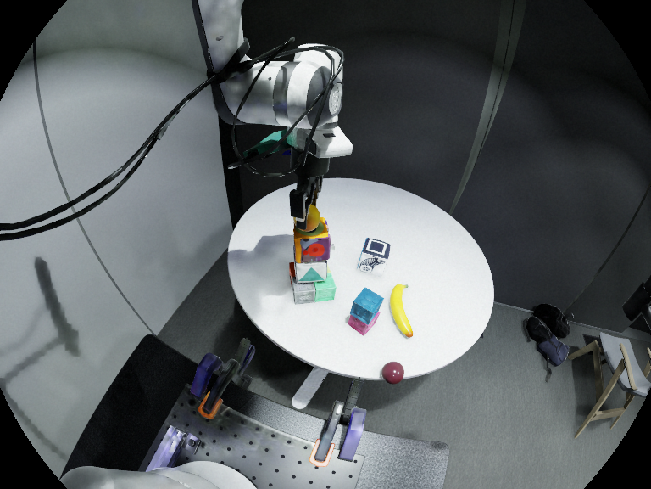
**Question:** Find the distance between the yellow banana at 393,301 and the camera. Give it in meters. Just the number.
**Answer:** 0.63

**Question:** Find the distance between the backpack at 542,345 and the camera. Give it in meters. Just the number.
**Answer:** 1.22

**Question:** Find the distance between the surface at 524,431 and the camera. Give it in meters. Just the number.
**Answer:** 0.82

**Question:** Find the distance between the blue building block at 366,311 and the camera. Give it in meters. Just the number.
**Answer:** 0.53

**Question:** Find the distance between the surface at 387,22 and the camera. Give it in meters. Just the number.
**Answer:** 0.80

